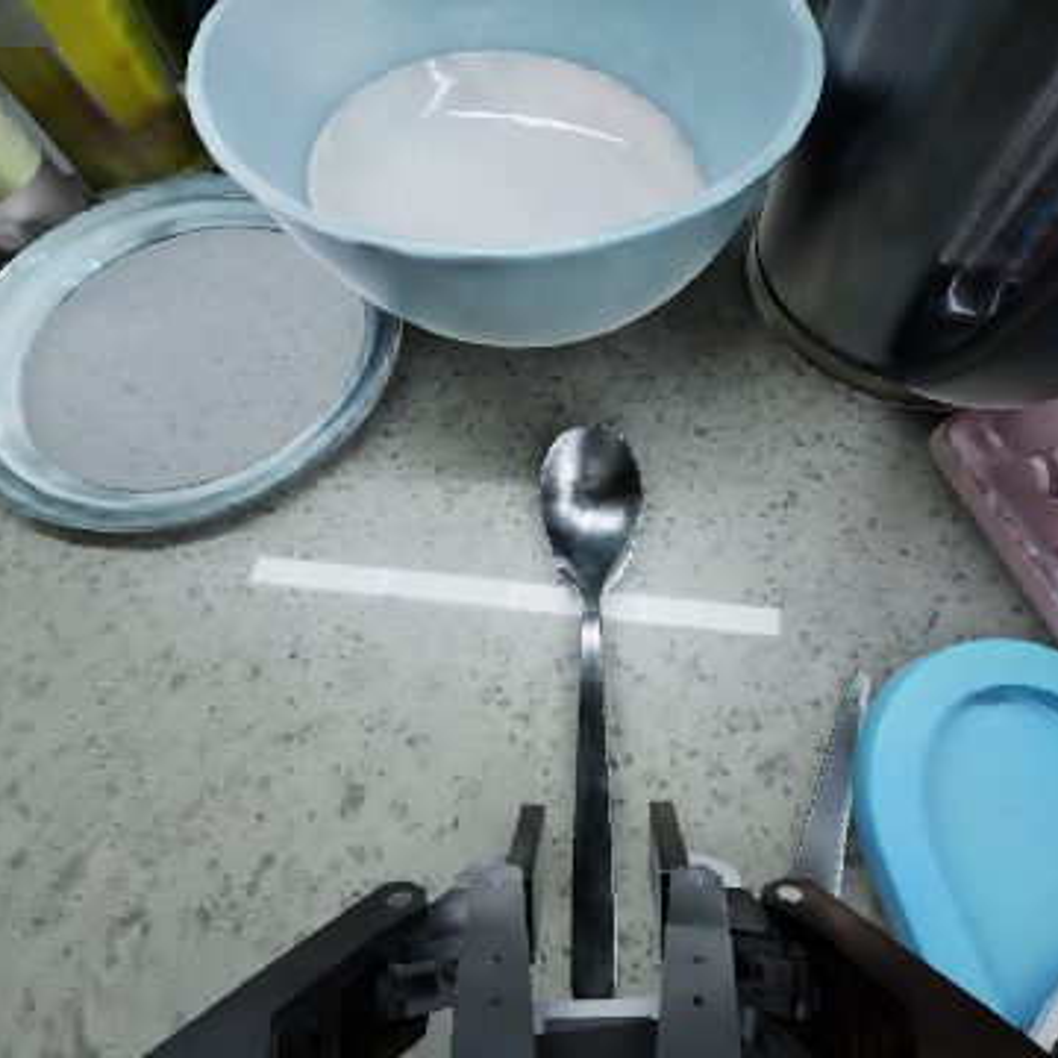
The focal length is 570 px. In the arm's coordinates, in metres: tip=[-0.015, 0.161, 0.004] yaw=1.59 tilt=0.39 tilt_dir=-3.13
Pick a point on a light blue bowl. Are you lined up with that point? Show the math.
Light blue bowl: at (251, 54)
Spot straight below the gripper: (597, 832)
Offset right in the image ≈ -0.131 m
Offset up in the image ≈ 0.265 m
Image right, in the arm's axes = (cos(yaw), sin(yaw)) = (cos(1.59), sin(1.59)) = (-0.019, 1.000)
Image up, in the arm's axes = (-sin(yaw), cos(yaw)) = (-1.000, -0.019)
Move = offset right × image right + offset up × image up = -0.131 × (-0.019, 1.000) + 0.265 × (-1.000, -0.019) = (-0.263, -0.136) m
Target = tip + move = (-0.015, 0.161) + (-0.263, -0.136) = (-0.278, 0.025) m
Length of the move = √((-0.263)² + (-0.136)²) = 0.296 m
Lined up (within 0.02 m)? 0.296 ≥ 0.02, so no
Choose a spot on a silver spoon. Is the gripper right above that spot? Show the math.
Silver spoon: at (586, 551)
Spot straight below the gripper: (597, 832)
Offset right in the image ≈ -0.005 m
Offset up in the image ≈ 0.096 m
Image right, in the arm's axes = (cos(yaw), sin(yaw)) = (cos(1.59), sin(1.59)) = (-0.019, 1.000)
Image up, in the arm's axes = (-sin(yaw), cos(yaw)) = (-1.000, -0.019)
Move = offset right × image right + offset up × image up = -0.005 × (-0.019, 1.000) + 0.096 × (-1.000, -0.019) = (-0.096, -0.007) m
Target = tip + move = (-0.015, 0.161) + (-0.096, -0.007) = (-0.111, 0.154) m
Length of the move = √((-0.096)² + (-0.007)²) = 0.096 m
Lined up (within 0.02 m)? 0.096 ≥ 0.02, so no
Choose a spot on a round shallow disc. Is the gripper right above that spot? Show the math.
Round shallow disc: at (213, 327)
Spot straight below the gripper: (597, 832)
Offset right in the image ≈ -0.178 m
Offset up in the image ≈ 0.205 m
Image right, in the arm's axes = (cos(yaw), sin(yaw)) = (cos(1.59), sin(1.59)) = (-0.019, 1.000)
Image up, in the arm's axes = (-sin(yaw), cos(yaw)) = (-1.000, -0.019)
Move = offset right × image right + offset up × image up = -0.178 × (-0.019, 1.000) + 0.205 × (-1.000, -0.019) = (-0.202, -0.182) m
Target = tip + move = (-0.015, 0.161) + (-0.202, -0.182) = (-0.217, -0.021) m
Length of the move = √((-0.202)² + (-0.182)²) = 0.272 m
Lined up (within 0.02 m)? 0.272 ≥ 0.02, so no
